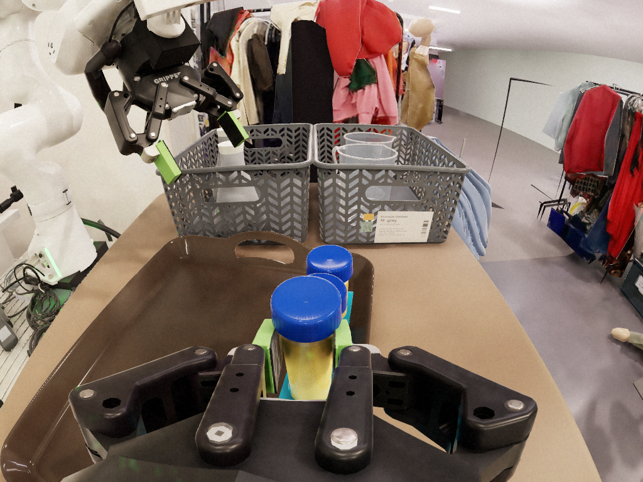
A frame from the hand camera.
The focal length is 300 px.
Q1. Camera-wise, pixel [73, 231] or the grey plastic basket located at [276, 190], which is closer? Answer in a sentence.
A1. Of pixel [73, 231] and the grey plastic basket located at [276, 190], the lower depth value goes to the grey plastic basket located at [276, 190].

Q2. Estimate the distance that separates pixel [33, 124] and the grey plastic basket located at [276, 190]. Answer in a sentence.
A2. The real-world distance between pixel [33, 124] and the grey plastic basket located at [276, 190] is approximately 521 mm.

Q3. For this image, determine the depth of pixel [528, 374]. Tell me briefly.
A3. The camera sees pixel [528, 374] at a depth of 238 mm.

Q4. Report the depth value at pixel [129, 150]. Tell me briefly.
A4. From the lens, pixel [129, 150] is about 226 mm away.

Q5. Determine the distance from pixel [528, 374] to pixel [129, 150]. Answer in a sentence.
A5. The direct distance between pixel [528, 374] and pixel [129, 150] works out to 443 mm.

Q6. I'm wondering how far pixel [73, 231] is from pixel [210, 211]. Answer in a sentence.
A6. In the real scene, pixel [210, 211] and pixel [73, 231] are separated by 409 mm, point to point.

